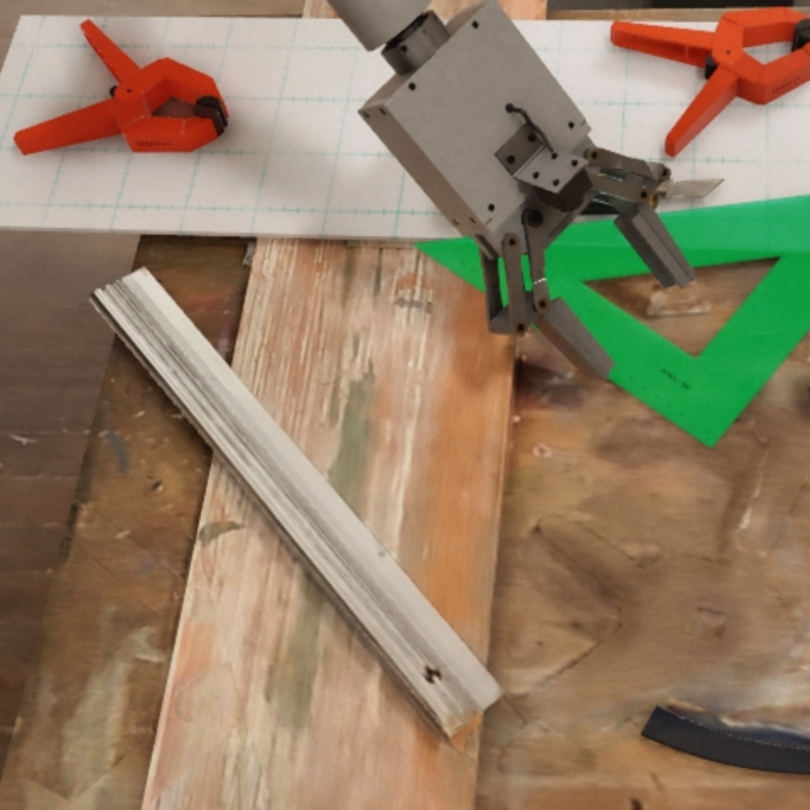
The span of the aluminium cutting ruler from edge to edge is 4.1 cm.
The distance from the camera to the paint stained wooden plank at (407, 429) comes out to 88.0 cm.
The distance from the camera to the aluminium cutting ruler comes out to 94.4 cm.
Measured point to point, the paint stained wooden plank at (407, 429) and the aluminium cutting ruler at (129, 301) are 21.9 cm apart.
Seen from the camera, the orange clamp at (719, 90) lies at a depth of 96.2 cm.
